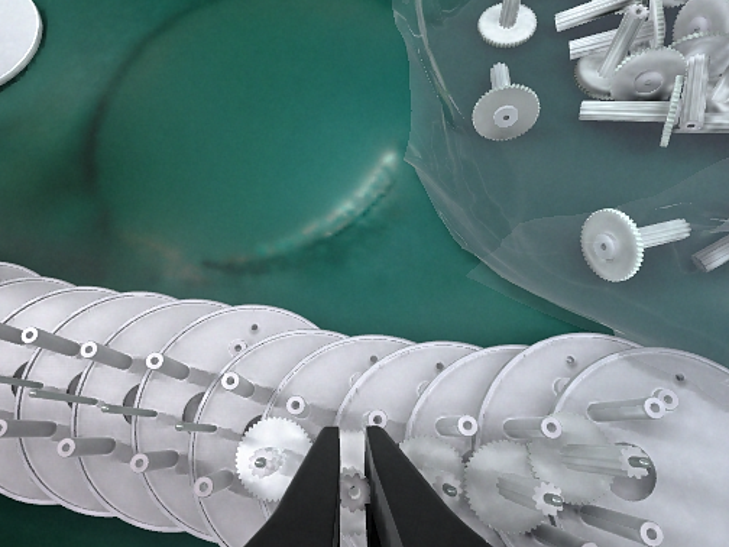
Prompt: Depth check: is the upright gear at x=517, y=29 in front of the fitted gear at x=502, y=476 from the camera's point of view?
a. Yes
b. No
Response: b

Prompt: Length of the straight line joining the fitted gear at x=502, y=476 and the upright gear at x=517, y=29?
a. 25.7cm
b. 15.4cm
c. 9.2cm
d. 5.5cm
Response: b

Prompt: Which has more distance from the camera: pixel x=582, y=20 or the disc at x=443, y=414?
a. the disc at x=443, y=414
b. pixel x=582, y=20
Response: b

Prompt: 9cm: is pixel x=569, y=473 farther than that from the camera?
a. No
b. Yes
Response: b

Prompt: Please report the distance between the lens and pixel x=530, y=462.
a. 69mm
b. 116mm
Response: b

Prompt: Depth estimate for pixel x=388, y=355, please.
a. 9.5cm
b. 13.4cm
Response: b

